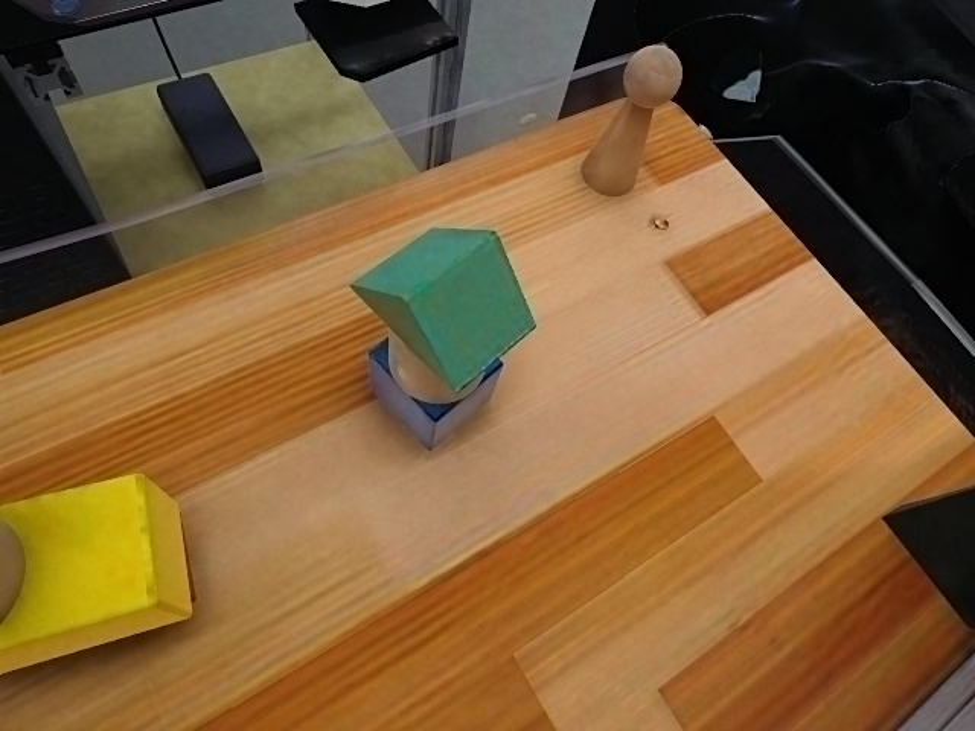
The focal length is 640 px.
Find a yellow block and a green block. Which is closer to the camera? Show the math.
Yellow block: at (92, 597), depth ≈ 12.5 cm
Green block: at (459, 319), depth ≈ 14.9 cm
Depths: 12.5 < 14.9
Answer: yellow block
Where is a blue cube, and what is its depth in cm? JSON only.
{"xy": [416, 421], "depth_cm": 19.5}
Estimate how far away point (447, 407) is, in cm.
18.5
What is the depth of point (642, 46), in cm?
43.3
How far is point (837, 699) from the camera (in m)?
0.19
